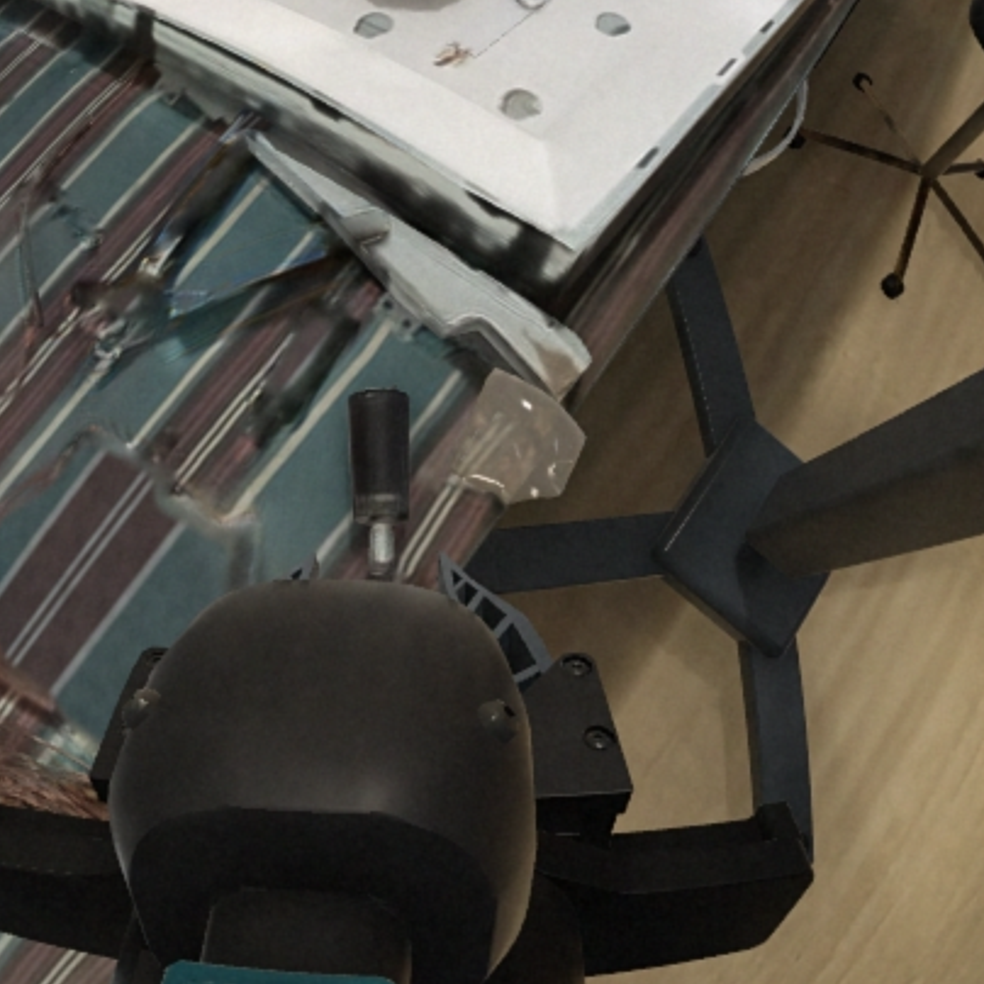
Query: What's the left-right and up-down distance between where the gripper is pointing and the translucent beige scrap near (x=495, y=454), in meters? Positive means left and down.
Result: (-0.037, -0.011)
Query: In the wrist cam, what up/down offset separates the end effector's pointing axis from the surface at (x=337, y=137), in meters? Use signs: + is down.
Result: -0.111
Query: Looking at the wrist camera feed, what's the up/down separation between the surface at (x=259, y=47) and the gripper's pointing line, in meters? Positive means down.
Result: -0.152
Query: What advance is still needed to bring the fingertips level with the translucent beige scrap near (x=495, y=454), in meters?
Result: 0.056
Query: What's the camera's distance to the surface at (x=259, y=47), in meters?
Result: 0.248
Query: Report the distance the surface at (x=337, y=137) lies ahead of the fingertips along the gripper's heading. Give it in meters.
Result: 0.136
